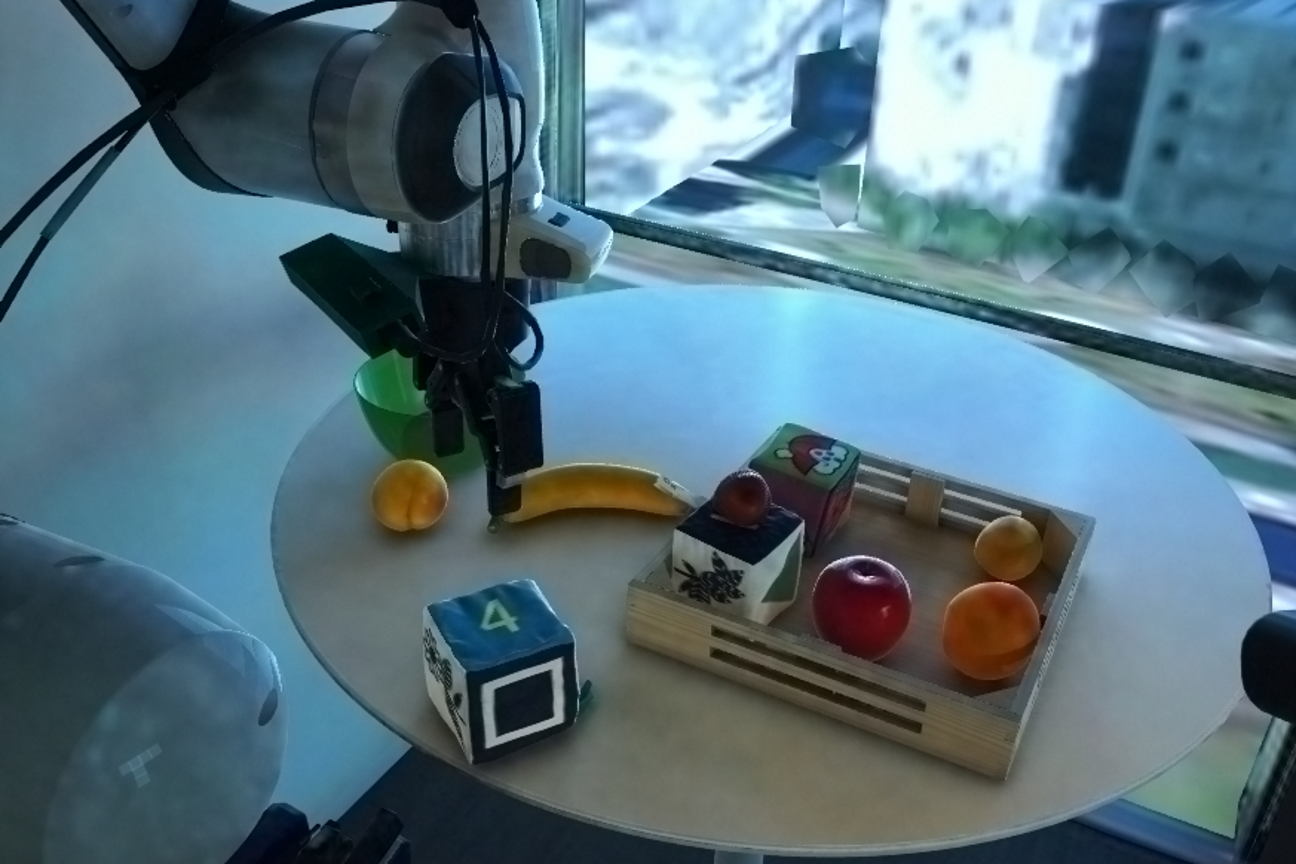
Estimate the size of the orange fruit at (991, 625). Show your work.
Real size ≈ 7.1 cm
Edge pixels: (991, 582), (991, 679)
Size in pixels = 679 - 582 = 97 px
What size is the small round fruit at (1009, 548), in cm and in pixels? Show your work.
Real size ≈ 5.6 cm
Edge pixels: (987, 571), (1033, 525)
Size in pixels = sqrt((1033 - 987)^2 + (571 - 525)^2) = 65 px
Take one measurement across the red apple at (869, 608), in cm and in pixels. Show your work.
Real size ≈ 7.5 cm
Edge pixels: (813, 588), (908, 622)
Size in pixels = sqrt((908 - 813)^2 + (622 - 588)^2) = 101 px
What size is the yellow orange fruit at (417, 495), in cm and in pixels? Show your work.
Real size ≈ 6.2 cm
Edge pixels: (371, 495), (447, 495)
Size in pixels = 447 - 371 = 76 px
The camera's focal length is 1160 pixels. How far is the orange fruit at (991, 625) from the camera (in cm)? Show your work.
Depth = focal length * real size / size in pixels = 1160 * 7.1 / 97 = 84.9 cm
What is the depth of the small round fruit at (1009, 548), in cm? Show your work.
Depth = focal length * real size / size in pixels = 1160 * 5.6 / 65 = 99.9 cm
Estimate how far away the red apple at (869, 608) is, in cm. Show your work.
Depth = focal length * real size / size in pixels = 1160 * 7.5 / 101 = 86.1 cm
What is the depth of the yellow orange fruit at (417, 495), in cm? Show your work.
Depth = focal length * real size / size in pixels = 1160 * 6.2 / 76 = 94.6 cm
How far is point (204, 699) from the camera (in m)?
0.343
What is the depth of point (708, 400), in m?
1.240
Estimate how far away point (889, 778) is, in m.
0.789
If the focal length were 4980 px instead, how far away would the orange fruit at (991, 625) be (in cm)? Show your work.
Depth = focal length * real size / size in pixels = 4980 * 7.1 / 97 = 364.5 cm
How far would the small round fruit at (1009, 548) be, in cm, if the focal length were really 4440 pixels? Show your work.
Depth = focal length * real size / size in pixels = 4440 * 5.6 / 65 = 382.5 cm
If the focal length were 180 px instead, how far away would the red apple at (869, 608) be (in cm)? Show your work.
Depth = focal length * real size / size in pixels = 180 * 7.5 / 101 = 13.4 cm
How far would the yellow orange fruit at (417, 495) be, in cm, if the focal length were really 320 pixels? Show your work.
Depth = focal length * real size / size in pixels = 320 * 6.2 / 76 = 26.1 cm
